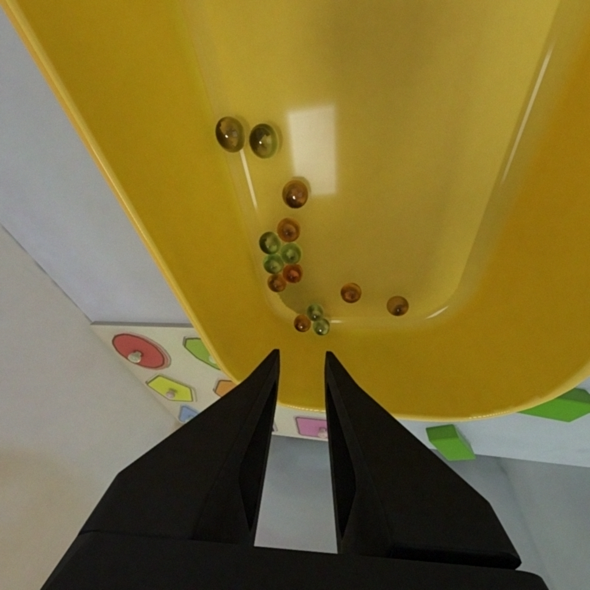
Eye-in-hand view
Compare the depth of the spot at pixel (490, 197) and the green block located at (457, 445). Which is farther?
the green block located at (457, 445)
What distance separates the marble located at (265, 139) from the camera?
9.0 cm
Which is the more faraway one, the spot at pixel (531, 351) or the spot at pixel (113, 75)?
the spot at pixel (531, 351)
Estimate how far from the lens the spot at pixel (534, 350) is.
9.8 cm
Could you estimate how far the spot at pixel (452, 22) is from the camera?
7.4 cm
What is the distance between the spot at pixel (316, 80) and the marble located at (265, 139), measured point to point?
3.0 cm
